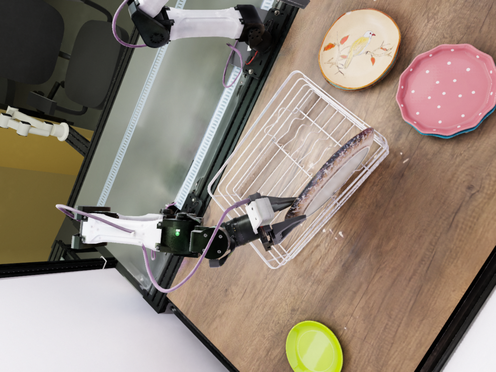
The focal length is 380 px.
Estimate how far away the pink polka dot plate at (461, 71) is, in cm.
82.3
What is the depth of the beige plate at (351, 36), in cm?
88.1
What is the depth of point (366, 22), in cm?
93.5
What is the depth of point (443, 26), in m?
0.855
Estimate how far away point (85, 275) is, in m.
1.295
